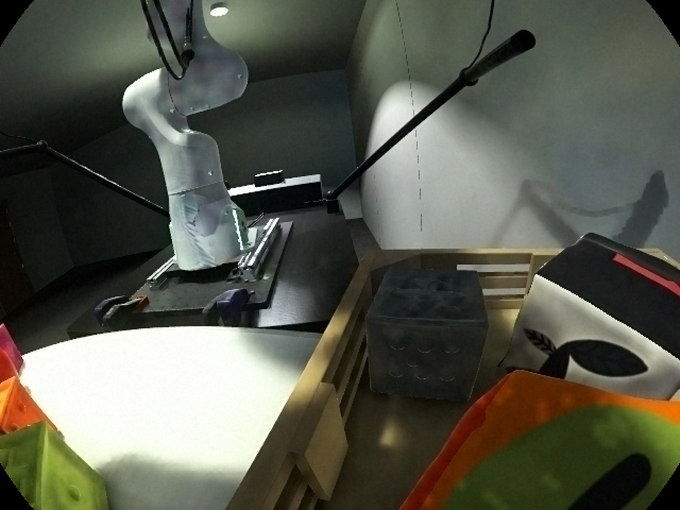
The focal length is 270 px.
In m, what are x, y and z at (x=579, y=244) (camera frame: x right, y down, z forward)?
(0.111, -0.005, 0.093)

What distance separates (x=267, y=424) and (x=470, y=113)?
1.08m

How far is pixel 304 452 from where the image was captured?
6.5 centimetres

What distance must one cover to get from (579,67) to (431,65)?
85.5cm

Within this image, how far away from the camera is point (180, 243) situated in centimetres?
44.0

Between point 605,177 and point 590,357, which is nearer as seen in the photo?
point 590,357

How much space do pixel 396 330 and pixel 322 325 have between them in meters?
0.23

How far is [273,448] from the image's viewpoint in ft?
0.22

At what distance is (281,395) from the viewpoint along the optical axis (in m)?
0.15

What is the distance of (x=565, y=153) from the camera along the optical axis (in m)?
0.46

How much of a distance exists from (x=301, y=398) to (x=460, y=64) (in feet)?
3.75

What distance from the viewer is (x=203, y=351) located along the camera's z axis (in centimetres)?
19.1

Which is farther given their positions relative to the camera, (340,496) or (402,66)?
(402,66)

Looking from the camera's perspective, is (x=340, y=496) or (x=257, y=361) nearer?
(x=340, y=496)

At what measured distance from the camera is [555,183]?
1.697ft

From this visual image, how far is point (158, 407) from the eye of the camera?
5.27 inches

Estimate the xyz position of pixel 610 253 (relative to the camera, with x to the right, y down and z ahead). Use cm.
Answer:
(11.8, -0.1, 7.9)
